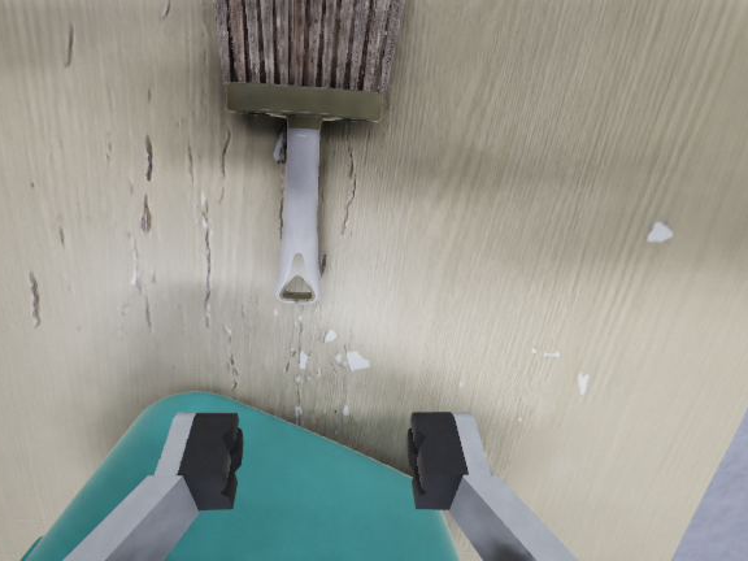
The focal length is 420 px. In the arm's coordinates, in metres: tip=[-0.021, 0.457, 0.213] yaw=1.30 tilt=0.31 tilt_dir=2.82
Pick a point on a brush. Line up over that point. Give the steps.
Brush: pixel (307, 70)
Spot straight below the gripper: (327, 257)
Gap right in the image ≈ -0.008 m
Gap up in the image ≈ 0.096 m
Image right, in the arm's axes = (cos(yaw), sin(yaw)) = (cos(1.30), sin(1.30)) = (0.267, 0.964)
Image up, in the arm's axes = (-sin(yaw), cos(yaw)) = (-0.964, 0.267)
Move = gap right * image right + gap up * image up = -0.008 * (0.267, 0.964) + 0.096 * (-0.964, 0.267) = (-0.095, 0.018) m
New position = tip + move = (-0.021, 0.457) + (-0.095, 0.018) = (-0.116, 0.475) m
Distance to move = sqrt((-0.095)^2 + 0.018^2) = 0.097 m
Lined up before the move (within 0.02 m)? 0.097 >= 0.02, so no
